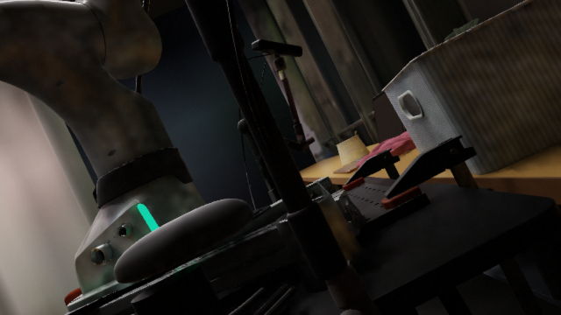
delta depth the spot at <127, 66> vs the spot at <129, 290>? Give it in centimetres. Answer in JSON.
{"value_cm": 10.9}
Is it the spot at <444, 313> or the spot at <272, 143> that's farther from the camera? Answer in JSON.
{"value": "spot at <444, 313>"}
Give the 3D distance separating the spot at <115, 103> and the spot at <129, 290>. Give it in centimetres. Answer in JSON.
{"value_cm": 23.4}
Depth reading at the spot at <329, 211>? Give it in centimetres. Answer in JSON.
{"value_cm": 30.7}
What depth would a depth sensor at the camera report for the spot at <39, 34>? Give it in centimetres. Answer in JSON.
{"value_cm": 45.2}
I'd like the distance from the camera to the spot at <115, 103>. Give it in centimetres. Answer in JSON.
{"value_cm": 49.6}
